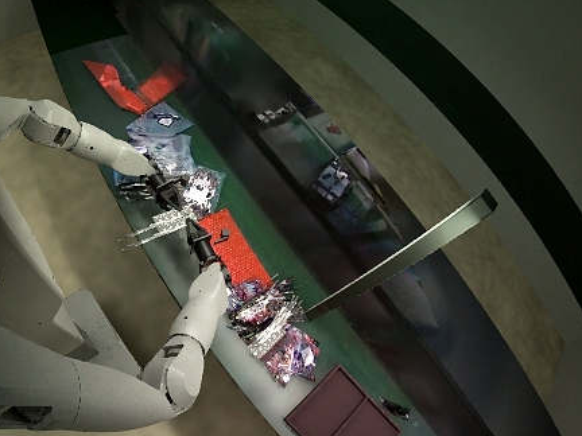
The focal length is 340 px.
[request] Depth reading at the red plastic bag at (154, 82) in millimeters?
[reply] 1492
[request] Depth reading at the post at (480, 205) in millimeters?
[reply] 552
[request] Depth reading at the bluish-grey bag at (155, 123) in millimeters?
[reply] 1374
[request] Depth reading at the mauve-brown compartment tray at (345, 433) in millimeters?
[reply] 1026
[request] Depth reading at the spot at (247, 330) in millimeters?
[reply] 1098
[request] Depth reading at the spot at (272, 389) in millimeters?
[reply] 1033
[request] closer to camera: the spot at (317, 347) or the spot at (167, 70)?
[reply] spot at (317, 347)
